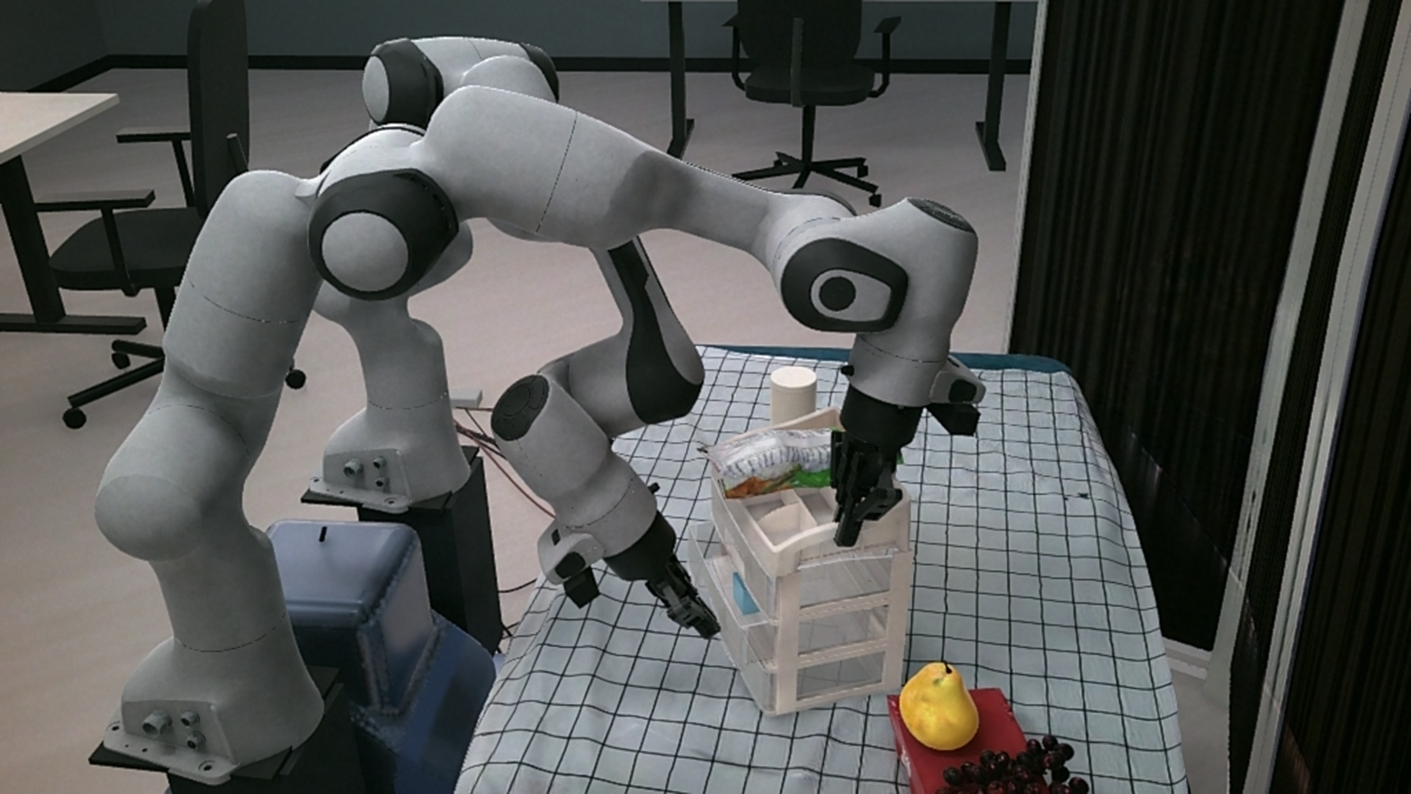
Q1. Could you tell me the width of the yellow pear?
A: 1.5 centimetres
B: 14.1 centimetres
C: 3.1 centimetres
D: 6.6 centimetres
A1. D

Q2. Depth to the yellow pear, please.
A: 32.8 centimetres
B: 224.2 centimetres
C: 62.3 centimetres
D: 118.2 centimetres
A2. D

